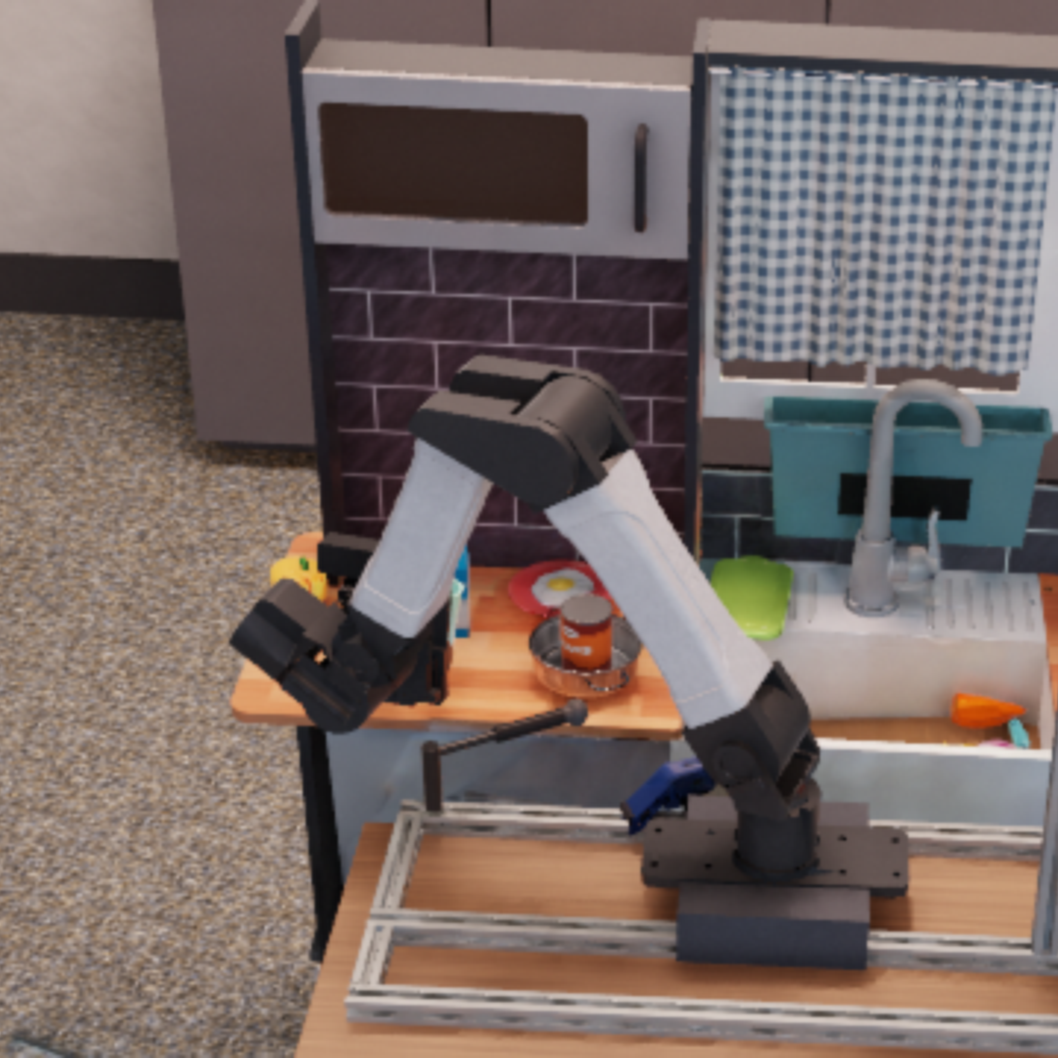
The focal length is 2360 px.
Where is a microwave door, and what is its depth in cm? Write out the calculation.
Pixel: (506, 198)
Edges: (308, 155), (690, 173)
Apparent size = √((690 - 308)² + (173 - 155)²) = 382 px
Real size ≈ 31.5 cm
Distance = focal length · real size / apparent size = 2360 · 31.5 / 382 = 194.6 cm
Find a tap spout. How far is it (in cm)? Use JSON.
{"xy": [944, 395], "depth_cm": 204.0}
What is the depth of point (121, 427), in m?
3.465
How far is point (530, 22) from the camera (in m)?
3.023
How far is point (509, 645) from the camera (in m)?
2.088
